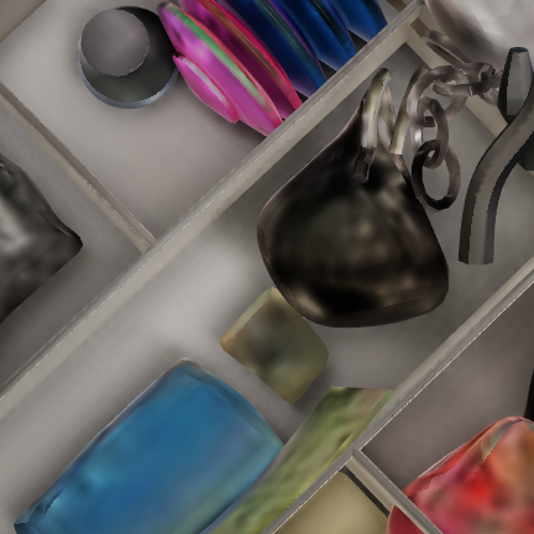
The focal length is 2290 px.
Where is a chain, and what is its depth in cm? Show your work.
Location: (453, 56)
Edge pixels: (426, 208), (463, 54)
Apparent size = sqrt((463 - 426)**2 + (208 - 54)**2) = 158 px
Actual size ~ 2.5 cm
Distance = focal length * actual size / apparent size = 2290 * 2.5 / 158 = 36.2 cm
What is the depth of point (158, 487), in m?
0.364
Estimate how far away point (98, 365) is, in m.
0.388
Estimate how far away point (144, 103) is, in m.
0.386
